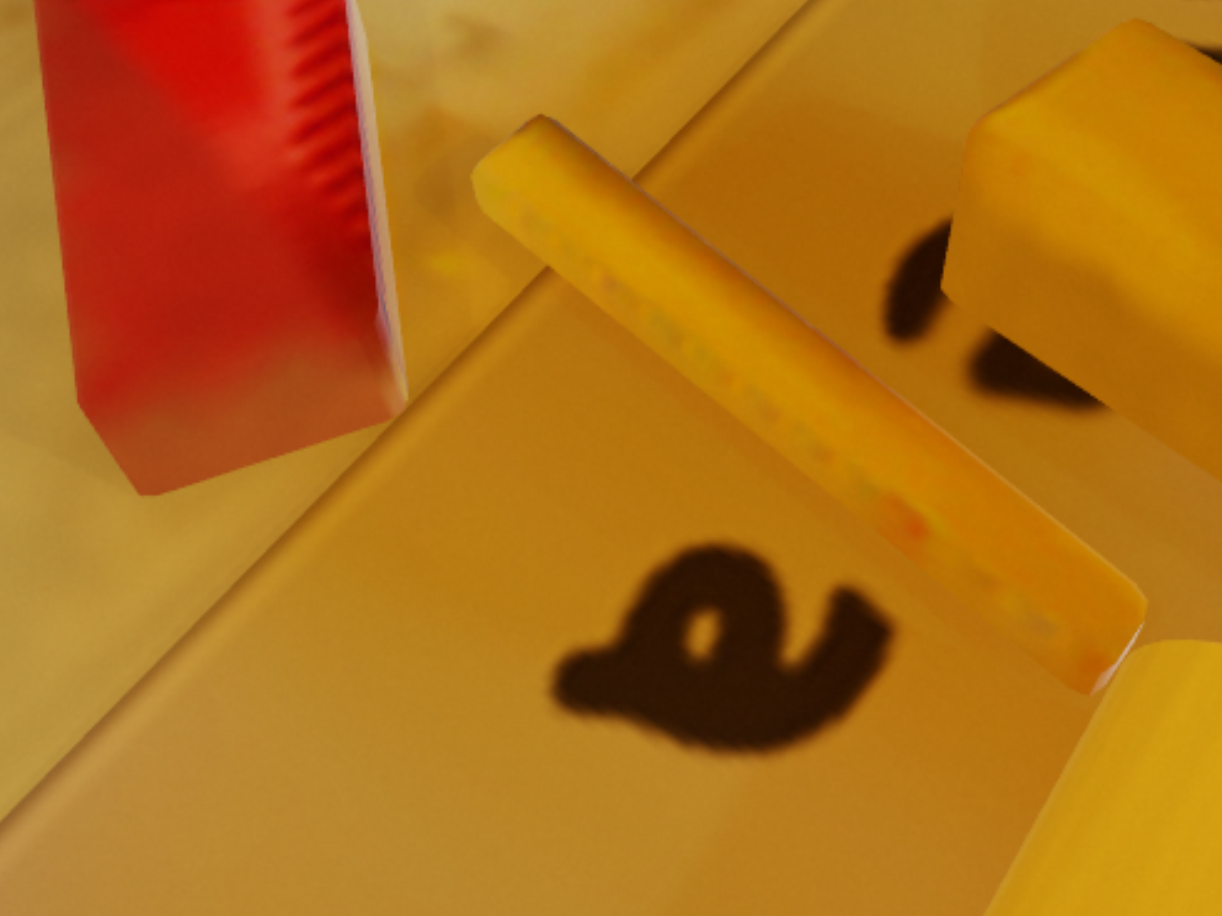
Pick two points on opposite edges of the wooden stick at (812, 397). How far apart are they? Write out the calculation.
True size ≈ 1.4 cm
Endpoints: (772, 447), (848, 354)
Apparent size = √((848 - 772)² + (447 - 354)²) = 120 px
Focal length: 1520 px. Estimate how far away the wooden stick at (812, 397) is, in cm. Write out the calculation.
Distance = focal length × true size / apparent size = 1520 × 1.4 / 120 = 17.7 cm
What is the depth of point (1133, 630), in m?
0.157
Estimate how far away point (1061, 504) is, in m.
0.173
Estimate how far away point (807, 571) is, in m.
0.172
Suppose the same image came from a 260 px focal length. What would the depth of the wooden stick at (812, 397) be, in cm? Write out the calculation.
Distance = focal length × true size / apparent size = 260 × 1.4 / 120 = 3.0 cm
